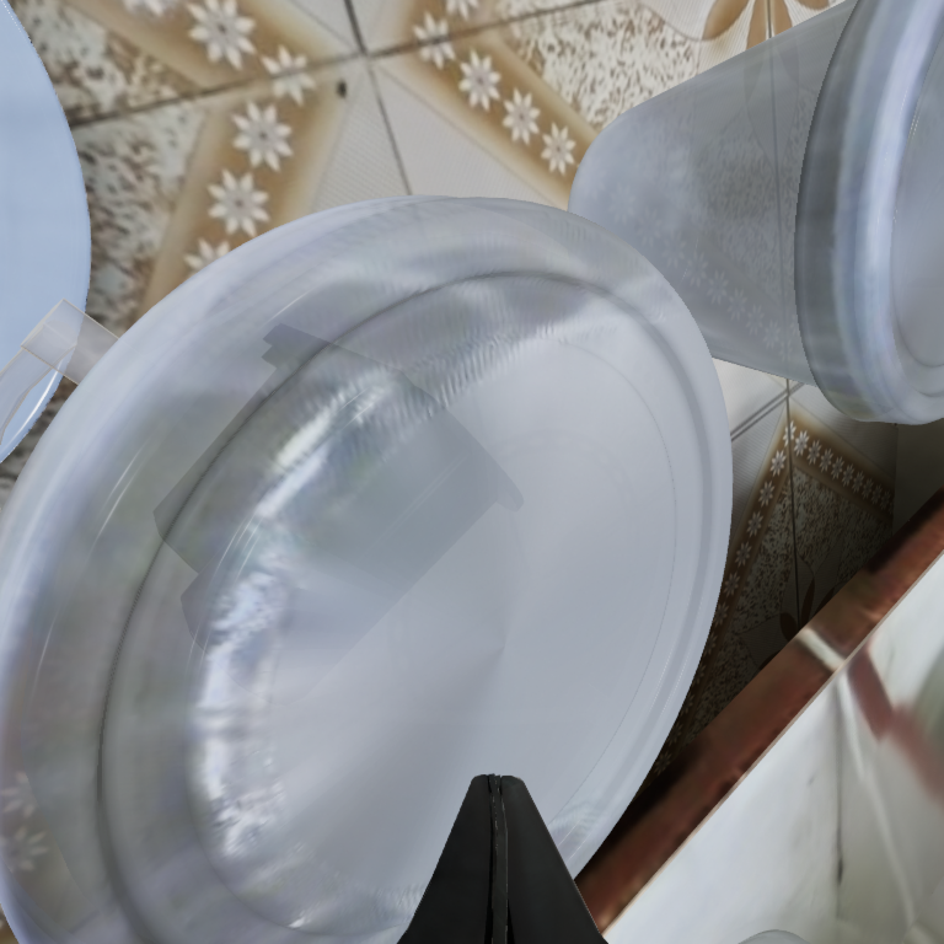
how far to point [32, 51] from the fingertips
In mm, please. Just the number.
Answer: 212
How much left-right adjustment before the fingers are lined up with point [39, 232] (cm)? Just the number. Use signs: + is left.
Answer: 12.5
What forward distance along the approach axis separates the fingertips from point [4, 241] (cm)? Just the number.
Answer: 11.2
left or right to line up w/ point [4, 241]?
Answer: left
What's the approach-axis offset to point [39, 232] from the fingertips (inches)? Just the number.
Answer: 4.5
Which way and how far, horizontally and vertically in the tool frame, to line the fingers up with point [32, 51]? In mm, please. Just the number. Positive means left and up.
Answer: 118, 132
